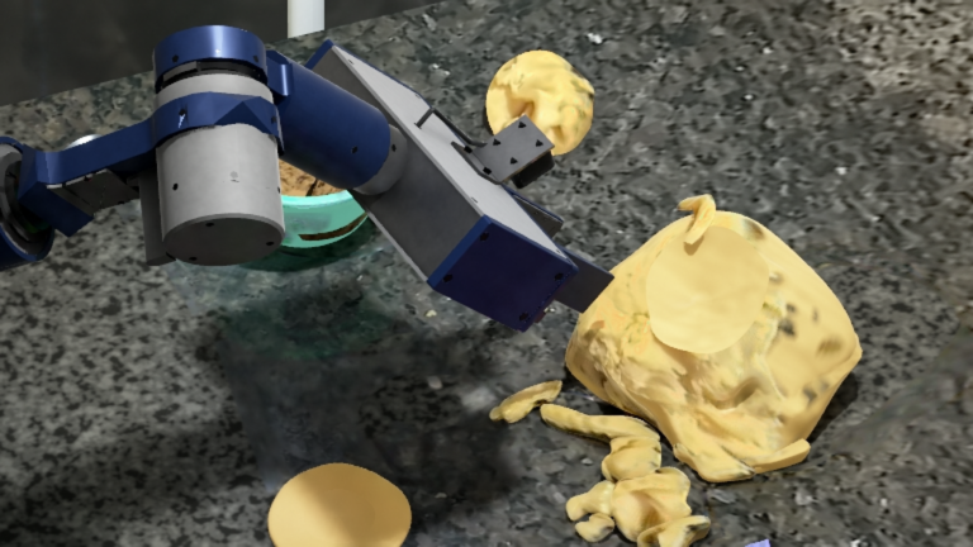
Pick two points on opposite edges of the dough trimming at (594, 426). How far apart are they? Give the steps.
Actual size: about 6.4 cm
Endpoints: (543, 418), (659, 436)
Size in the image = sqrt((659 - 543)^2 + (436 - 418)^2) = 117 px
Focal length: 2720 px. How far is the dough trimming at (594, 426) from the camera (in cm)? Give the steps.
Depth = focal length * actual size / size in the image = 2720 * 6.4 / 117 = 148.8 cm
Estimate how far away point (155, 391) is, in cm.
150.1
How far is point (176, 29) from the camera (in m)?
2.84
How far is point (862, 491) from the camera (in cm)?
147.1
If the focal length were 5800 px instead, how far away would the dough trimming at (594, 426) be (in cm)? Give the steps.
Depth = focal length * actual size / size in the image = 5800 * 6.4 / 117 = 317.3 cm
